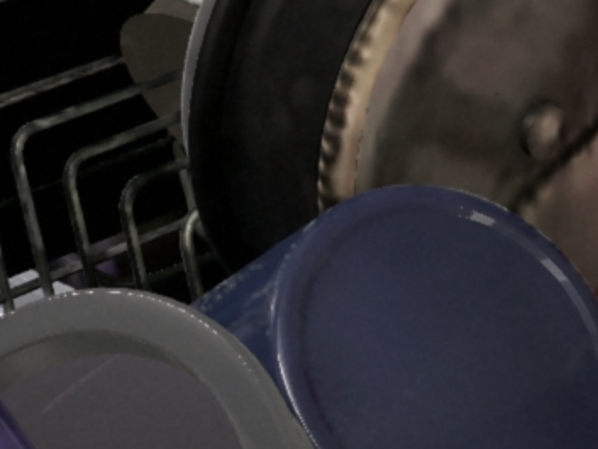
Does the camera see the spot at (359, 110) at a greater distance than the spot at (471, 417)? Yes.
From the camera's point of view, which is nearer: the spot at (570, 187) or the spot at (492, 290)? The spot at (492, 290).
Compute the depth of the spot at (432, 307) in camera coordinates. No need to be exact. Around 28 cm.
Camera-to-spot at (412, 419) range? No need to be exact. Around 27 cm.
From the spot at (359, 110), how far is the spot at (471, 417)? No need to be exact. Around 7 cm.
